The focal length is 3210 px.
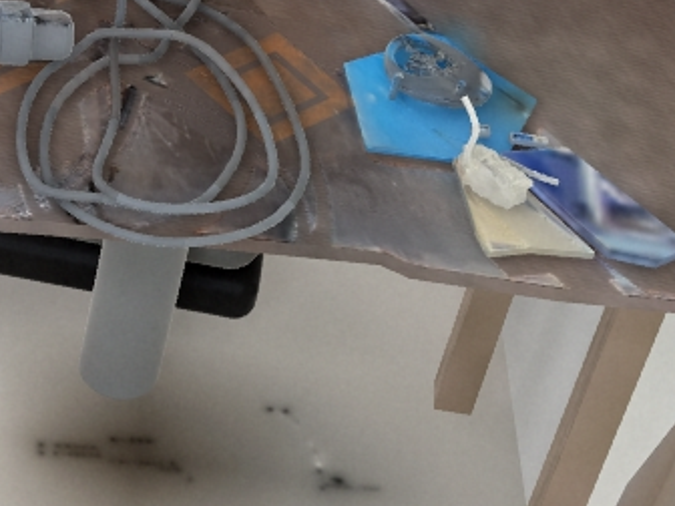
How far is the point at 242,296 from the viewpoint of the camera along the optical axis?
3.658m

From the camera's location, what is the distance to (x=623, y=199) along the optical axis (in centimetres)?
297.6

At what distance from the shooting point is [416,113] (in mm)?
3012

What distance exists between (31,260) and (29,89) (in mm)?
732

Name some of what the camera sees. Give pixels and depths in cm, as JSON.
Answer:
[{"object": "yellow notebook", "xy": [519, 227], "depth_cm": 293.4}]

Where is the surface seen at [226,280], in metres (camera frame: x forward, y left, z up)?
(3.653, 0.127, -0.031)

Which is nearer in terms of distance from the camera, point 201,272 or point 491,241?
point 491,241

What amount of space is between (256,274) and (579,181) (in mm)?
769

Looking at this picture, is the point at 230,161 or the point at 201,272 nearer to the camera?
the point at 230,161

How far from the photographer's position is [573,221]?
2950mm

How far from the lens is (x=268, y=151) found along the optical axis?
291.7 centimetres

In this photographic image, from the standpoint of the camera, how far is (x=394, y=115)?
9.858 ft

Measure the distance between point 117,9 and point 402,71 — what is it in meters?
0.274

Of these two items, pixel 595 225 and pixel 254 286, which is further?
pixel 254 286

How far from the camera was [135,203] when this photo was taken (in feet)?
9.306

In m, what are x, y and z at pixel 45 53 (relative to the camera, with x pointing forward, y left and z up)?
(2.936, 0.267, 0.183)

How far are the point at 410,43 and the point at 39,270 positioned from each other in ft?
2.485

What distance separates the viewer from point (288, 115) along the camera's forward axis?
2980 mm
